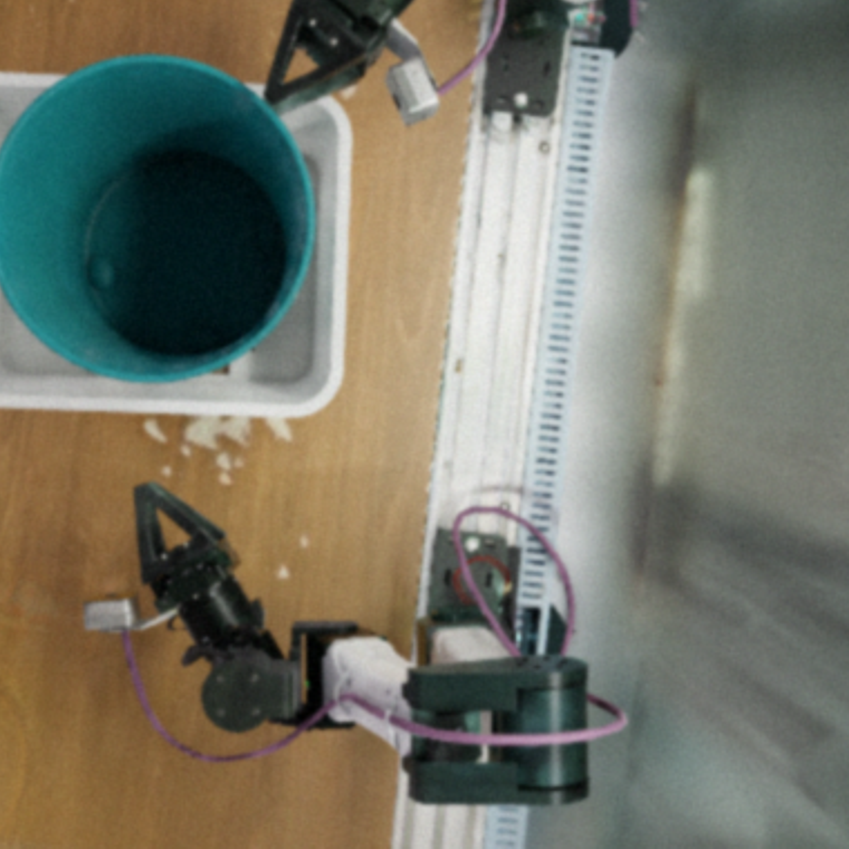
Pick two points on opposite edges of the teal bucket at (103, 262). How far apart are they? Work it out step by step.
True size ~ 24.7 cm
Opposite edges: (33, 101), (266, 334)
Apparent size = sqrt((266 - 33)**2 + (334 - 101)**2) = 330 px
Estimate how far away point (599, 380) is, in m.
1.342
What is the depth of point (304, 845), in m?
1.328
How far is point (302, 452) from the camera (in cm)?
132.7
